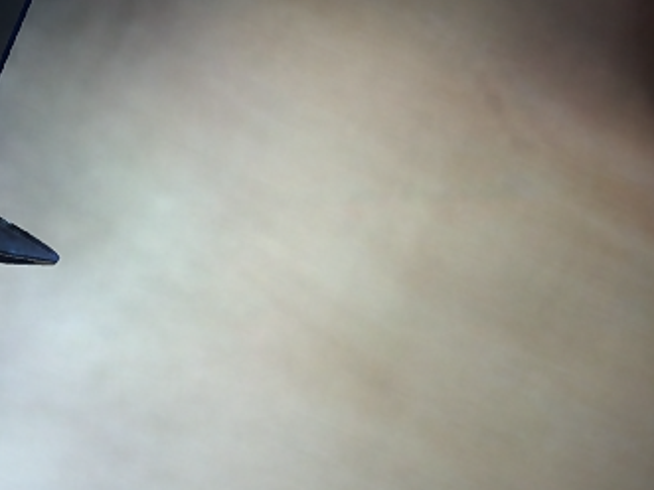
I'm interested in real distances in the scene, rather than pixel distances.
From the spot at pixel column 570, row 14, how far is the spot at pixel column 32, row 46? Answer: approximately 0.11 metres
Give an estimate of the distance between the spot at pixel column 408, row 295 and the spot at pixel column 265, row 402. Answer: approximately 0.04 metres
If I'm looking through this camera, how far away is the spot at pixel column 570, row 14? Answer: approximately 0.48 metres
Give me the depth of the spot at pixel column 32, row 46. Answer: approximately 0.47 metres
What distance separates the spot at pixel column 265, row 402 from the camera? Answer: approximately 0.47 metres
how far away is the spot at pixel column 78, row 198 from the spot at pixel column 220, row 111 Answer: approximately 0.03 metres
